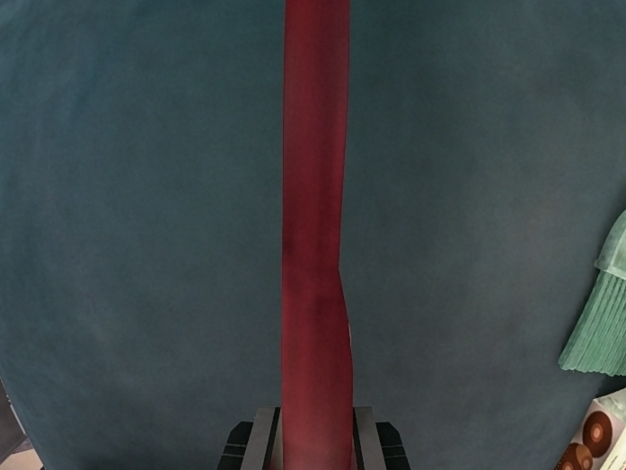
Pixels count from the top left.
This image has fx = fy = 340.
[request] Need the camera-distance difference: the point at 173,364 minus the point at 388,449. Measure in mm. Tell me briefly.
[reply] Looks like 87 mm.
[request] Quick one: depth of the dark red folded fan @ 315,162? Measure in mm. Tell me briefly.
[reply] About 65 mm from the camera.
[request] Estimate how far the dark red folded fan @ 315,162 lies from the point at 594,349 in the physical scene. Measure in mm. Tell me briefly.
[reply] Estimated: 202 mm.
[request] From the camera's point of view, is the point at 492,303 more than 300 mm away? True or false?
[reply] false
[request] Estimate the true distance between the point at 603,234 and the point at 388,449. Measure in mm. Tell me briefly.
[reply] Around 172 mm.
[request] please estimate depth for the point at 106,307
Measure in mm. Answer in a sentence.
[reply] That's 159 mm.
